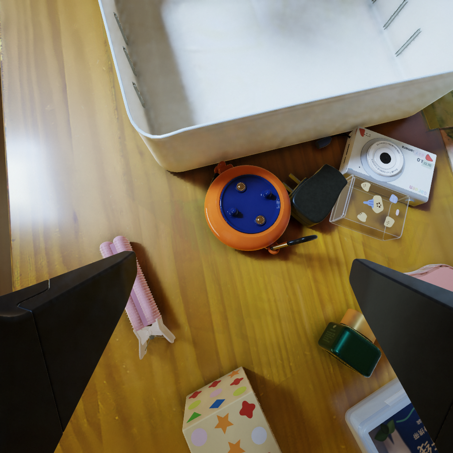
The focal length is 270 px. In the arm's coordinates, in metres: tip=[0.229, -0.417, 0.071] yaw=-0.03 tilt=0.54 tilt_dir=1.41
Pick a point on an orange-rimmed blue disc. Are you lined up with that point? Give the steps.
Orange-rimmed blue disc: at (252, 212)
Spot straight below the gripper: (218, 272)
Error right in the image ≈ 0.025 m
Error up in the image ≈ 0.054 m
Image right, in the arm's axes = (cos(yaw), sin(yaw)) = (cos(-0.03), sin(-0.03)) = (1.000, -0.030)
Image up, in the arm's axes = (-sin(yaw), cos(yaw)) = (0.030, 1.000)
Move = error right × image right + error up × image up = 0.025 × (1.000, -0.030) + 0.054 × (0.030, 1.000) = (0.027, 0.053) m
New position = tip + move = (0.229, -0.417) + (0.027, 0.053) = (0.256, -0.364) m
Length of the move = √(0.027² + 0.053²) = 0.059 m
Lined up (within 0.02 m)? 0.059 ≥ 0.02, so no
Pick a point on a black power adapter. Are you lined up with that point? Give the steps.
Black power adapter: at (306, 199)
Spot straight below the gripper: (218, 272)
Error right in the image ≈ 0.080 m
Error up in the image ≈ 0.071 m
Image right, in the arm's axes = (cos(yaw), sin(yaw)) = (cos(-0.03), sin(-0.03)) = (1.000, -0.030)
Image up, in the arm's axes = (-sin(yaw), cos(yaw)) = (0.030, 1.000)
Move = error right × image right + error up × image up = 0.080 × (1.000, -0.030) + 0.071 × (0.030, 1.000) = (0.082, 0.069) m
New position = tip + move = (0.229, -0.417) + (0.082, 0.069) = (0.311, -0.348) m
Length of the move = √(0.082² + 0.069²) = 0.107 m
Lined up (within 0.02 m)? 0.107 ≥ 0.02, so no
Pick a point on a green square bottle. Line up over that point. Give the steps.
Green square bottle: at (355, 355)
Spot straight below the gripper: (218, 272)
Error right in the image ≈ 0.114 m
Error up in the image ≈ -0.065 m
Image right, in the arm's axes = (cos(yaw), sin(yaw)) = (cos(-0.03), sin(-0.03)) = (1.000, -0.030)
Image up, in the arm's axes = (-sin(yaw), cos(yaw)) = (0.030, 1.000)
Move = error right × image right + error up × image up = 0.114 × (1.000, -0.030) + (-0.065) × (0.030, 1.000) = (0.112, -0.068) m
New position = tip + move = (0.229, -0.417) + (0.112, -0.068) = (0.341, -0.485) m
Length of the move = √(0.112² + (-0.068)²) = 0.131 m
Already lined up (within 0.02 m)? 0.131 ≥ 0.02, so no
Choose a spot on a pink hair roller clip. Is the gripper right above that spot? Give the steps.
Pink hair roller clip: at (142, 302)
Spot straight below the gripper: (218, 272)
Error right in the image ≈ -0.065 m
Error up in the image ≈ -0.028 m
Image right, in the arm's axes = (cos(yaw), sin(yaw)) = (cos(-0.03), sin(-0.03)) = (1.000, -0.030)
Image up, in the arm's axes = (-sin(yaw), cos(yaw)) = (0.030, 1.000)
Move = error right × image right + error up × image up = -0.065 × (1.000, -0.030) + (-0.028) × (0.030, 1.000) = (-0.066, -0.026) m
New position = tip + move = (0.229, -0.417) + (-0.066, -0.026) = (0.163, -0.443) m
Length of the move = √((-0.066)² + (-0.026)²) = 0.071 m
Lined up (within 0.02 m)? 0.071 ≥ 0.02, so no
